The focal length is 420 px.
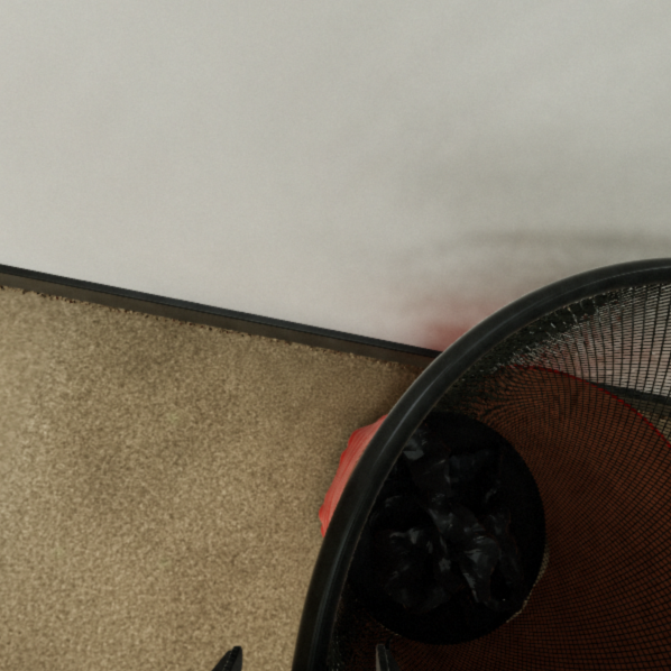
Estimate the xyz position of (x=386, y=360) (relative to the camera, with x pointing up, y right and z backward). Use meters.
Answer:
(-0.023, 0.047, -0.388)

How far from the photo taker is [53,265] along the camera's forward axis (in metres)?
0.311

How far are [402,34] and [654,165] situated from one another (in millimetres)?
85

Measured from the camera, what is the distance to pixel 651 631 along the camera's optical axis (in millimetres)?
241

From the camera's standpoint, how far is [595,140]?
120 mm

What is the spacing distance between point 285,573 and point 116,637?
13.3 cm

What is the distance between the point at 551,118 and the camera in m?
0.116

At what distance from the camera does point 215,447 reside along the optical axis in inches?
14.08

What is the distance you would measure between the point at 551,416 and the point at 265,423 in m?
0.224

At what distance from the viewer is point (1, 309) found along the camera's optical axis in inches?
14.57

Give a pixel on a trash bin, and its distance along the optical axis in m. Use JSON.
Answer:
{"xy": [595, 443], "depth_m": 0.273}

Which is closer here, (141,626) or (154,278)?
(154,278)

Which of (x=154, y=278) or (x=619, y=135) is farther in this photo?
(x=154, y=278)

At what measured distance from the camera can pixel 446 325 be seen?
0.286m

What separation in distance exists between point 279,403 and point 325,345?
6.5cm

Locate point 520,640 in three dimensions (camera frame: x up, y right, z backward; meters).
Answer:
(-0.223, 0.136, -0.305)

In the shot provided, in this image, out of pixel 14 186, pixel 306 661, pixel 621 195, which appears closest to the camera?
pixel 306 661

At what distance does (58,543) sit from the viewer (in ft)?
1.086
